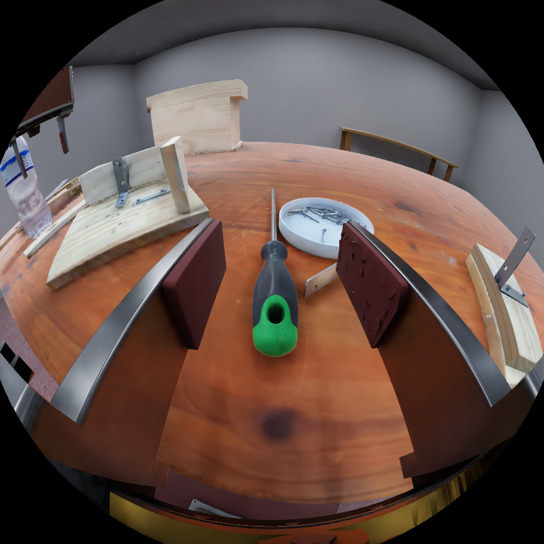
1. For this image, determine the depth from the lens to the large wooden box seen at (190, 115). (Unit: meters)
Roughly 0.404 m.
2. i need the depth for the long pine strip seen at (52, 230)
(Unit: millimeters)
I'd say 207 mm.
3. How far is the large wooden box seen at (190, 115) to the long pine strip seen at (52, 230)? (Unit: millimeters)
Looks like 443 mm.
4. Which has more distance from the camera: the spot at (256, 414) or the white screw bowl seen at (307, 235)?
The white screw bowl seen at (307, 235) is more distant.
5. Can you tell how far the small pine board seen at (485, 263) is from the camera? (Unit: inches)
5.0 in from the camera.
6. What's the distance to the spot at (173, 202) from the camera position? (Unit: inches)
It's about 8.3 in away.
